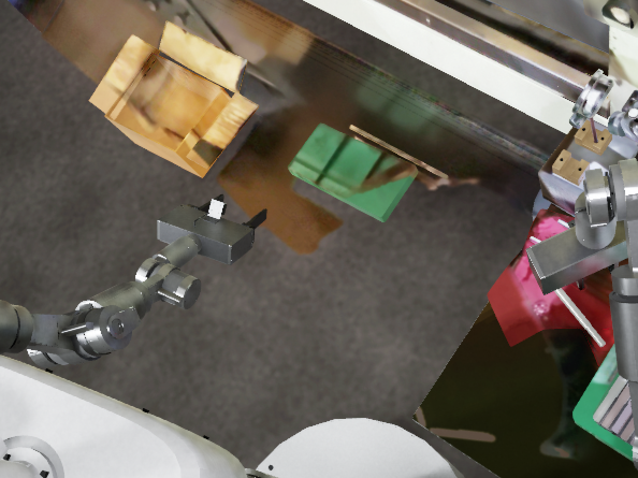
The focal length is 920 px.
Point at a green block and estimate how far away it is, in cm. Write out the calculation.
Position in the image: (350, 177)
Edge pixels: (337, 198), (366, 144)
Size in the image = √((366 - 337)² + (198 - 144)²) = 61 px
Real size ≈ 14.5 cm
Distance = focal length × real size / size in the image = 920 × 14.5 / 61 = 218.7 cm
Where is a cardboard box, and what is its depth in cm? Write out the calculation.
Position in the image: (202, 129)
Edge pixels: (145, 149), (211, 44)
Size in the image = √((211 - 145)² + (149 - 44)²) = 124 px
Real size ≈ 32.9 cm
Distance = focal length × real size / size in the image = 920 × 32.9 / 124 = 244.1 cm
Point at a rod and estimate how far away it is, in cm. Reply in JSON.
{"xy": [573, 307], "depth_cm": 139.0}
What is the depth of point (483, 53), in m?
1.468
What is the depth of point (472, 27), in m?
1.449
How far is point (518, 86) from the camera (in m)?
1.517
